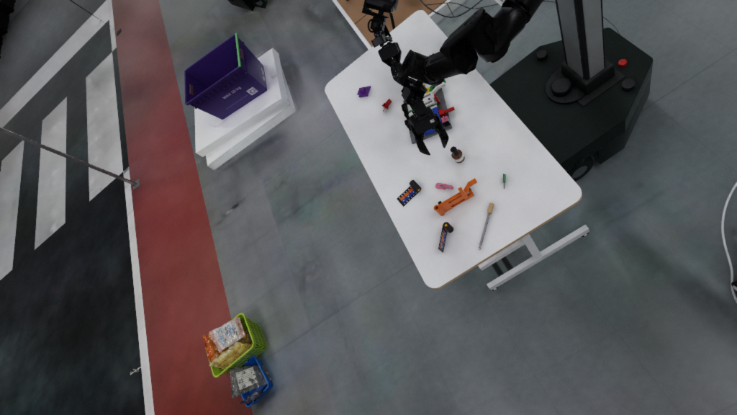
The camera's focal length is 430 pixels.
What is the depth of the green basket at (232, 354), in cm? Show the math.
Physical size ≈ 28.1 cm
Edges: (221, 326), (244, 363)
Size in the image = √((244 - 221)² + (363 - 326)²) = 44 px
Distance = focal length · physical size / size in the image = 430 · 28.1 / 44 = 274.6 cm
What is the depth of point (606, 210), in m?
2.037
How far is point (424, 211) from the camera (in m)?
1.616
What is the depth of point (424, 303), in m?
2.312
